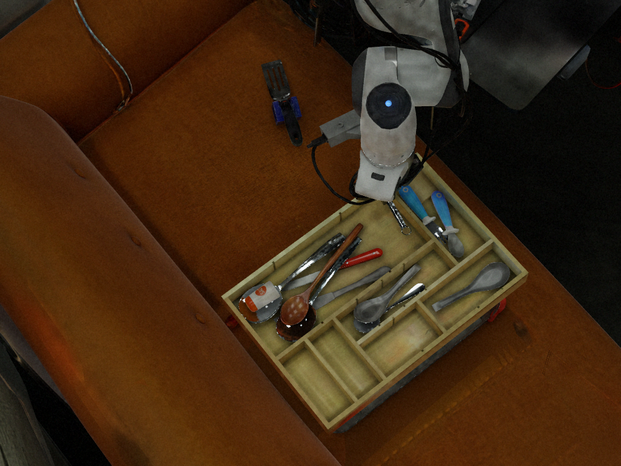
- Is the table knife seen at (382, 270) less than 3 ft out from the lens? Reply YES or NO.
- NO
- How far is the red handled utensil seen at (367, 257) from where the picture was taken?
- 7.1 ft
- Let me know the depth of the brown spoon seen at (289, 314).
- 7.0 ft
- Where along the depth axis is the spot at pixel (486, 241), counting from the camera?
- 7.1 ft
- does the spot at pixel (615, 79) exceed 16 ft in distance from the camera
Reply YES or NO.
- NO
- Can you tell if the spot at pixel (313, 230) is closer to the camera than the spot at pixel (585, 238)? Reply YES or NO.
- YES
